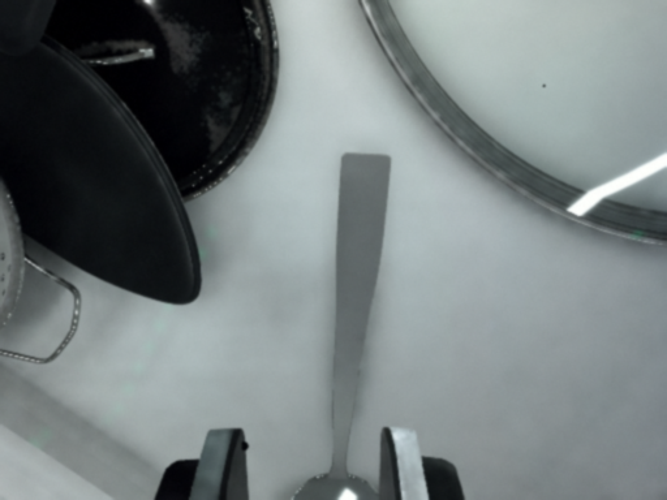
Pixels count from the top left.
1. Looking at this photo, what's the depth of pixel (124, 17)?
approx. 220 mm
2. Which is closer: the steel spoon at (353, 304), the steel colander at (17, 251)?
the steel colander
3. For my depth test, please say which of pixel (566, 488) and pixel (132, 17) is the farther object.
pixel (566, 488)
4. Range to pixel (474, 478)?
approx. 289 mm
